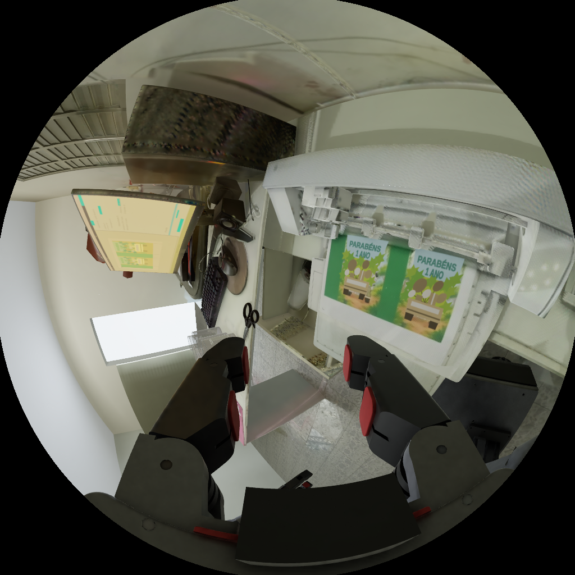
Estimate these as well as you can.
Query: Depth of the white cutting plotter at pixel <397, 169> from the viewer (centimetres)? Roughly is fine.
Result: around 20 cm
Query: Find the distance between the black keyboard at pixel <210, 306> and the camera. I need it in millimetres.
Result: around 823 mm
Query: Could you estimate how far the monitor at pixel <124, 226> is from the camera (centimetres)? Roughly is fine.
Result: around 38 cm
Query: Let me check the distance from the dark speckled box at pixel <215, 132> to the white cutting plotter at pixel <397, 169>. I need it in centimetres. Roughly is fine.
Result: around 40 cm
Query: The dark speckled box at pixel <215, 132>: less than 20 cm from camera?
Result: no
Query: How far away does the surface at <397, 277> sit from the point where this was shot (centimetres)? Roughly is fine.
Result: around 32 cm
